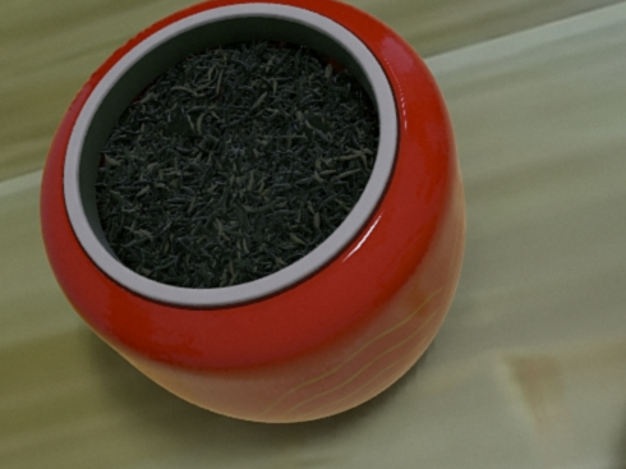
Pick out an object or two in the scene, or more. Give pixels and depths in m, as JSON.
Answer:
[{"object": "red tea caddy", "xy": [263, 362], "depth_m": 0.179}]

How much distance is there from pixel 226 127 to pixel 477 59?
5.47 inches

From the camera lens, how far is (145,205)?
20.5 centimetres

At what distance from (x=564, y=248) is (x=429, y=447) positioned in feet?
0.283

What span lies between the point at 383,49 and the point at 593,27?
143 mm

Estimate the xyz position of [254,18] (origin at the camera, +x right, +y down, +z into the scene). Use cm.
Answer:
(-1.7, -6.4, 21.4)

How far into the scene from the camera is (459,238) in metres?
0.214

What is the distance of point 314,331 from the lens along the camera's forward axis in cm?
17.7

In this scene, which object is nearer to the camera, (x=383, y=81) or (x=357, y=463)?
(x=383, y=81)

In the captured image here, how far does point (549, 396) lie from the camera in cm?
24.9

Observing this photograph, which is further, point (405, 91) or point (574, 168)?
point (574, 168)

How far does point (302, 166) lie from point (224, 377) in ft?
0.202

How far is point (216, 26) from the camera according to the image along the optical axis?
0.217 meters

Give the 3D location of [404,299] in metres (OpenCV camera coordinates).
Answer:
(0.023, 0.017, 0.188)

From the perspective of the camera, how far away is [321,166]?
0.201 meters

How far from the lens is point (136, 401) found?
0.901 ft

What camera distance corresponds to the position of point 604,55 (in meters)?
0.298

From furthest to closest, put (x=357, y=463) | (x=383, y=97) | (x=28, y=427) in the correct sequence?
1. (x=28, y=427)
2. (x=357, y=463)
3. (x=383, y=97)
